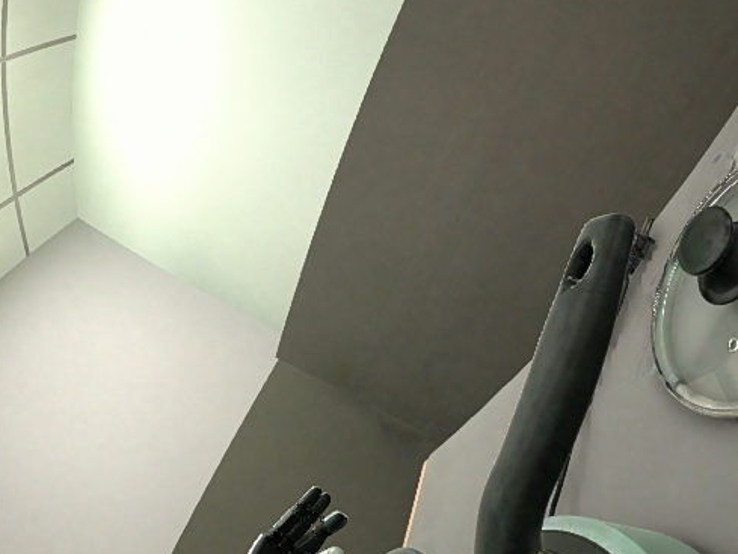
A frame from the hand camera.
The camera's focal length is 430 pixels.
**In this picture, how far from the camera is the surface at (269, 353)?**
68.9 inches

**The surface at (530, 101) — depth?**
25.7 inches

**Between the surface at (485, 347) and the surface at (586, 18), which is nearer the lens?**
The surface at (586, 18)

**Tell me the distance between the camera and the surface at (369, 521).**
41.9 inches

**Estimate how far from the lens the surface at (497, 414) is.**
21.2 inches

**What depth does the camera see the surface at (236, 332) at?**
69.4 inches

